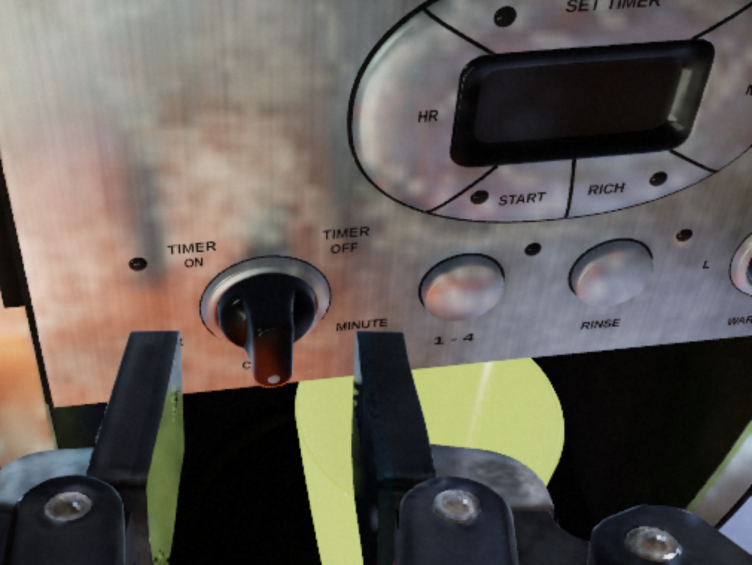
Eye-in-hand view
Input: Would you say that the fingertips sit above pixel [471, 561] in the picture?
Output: Yes
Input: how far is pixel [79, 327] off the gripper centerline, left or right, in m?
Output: Left 0.03 m
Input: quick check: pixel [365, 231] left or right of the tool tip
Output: Right
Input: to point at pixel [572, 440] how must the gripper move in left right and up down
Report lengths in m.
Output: Right 0.11 m, down 0.14 m
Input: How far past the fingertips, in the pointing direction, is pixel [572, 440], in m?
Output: 0.19 m
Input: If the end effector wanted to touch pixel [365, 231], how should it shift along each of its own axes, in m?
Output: Right 0.01 m, up 0.02 m, forward 0.01 m
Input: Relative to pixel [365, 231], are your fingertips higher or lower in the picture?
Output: Lower
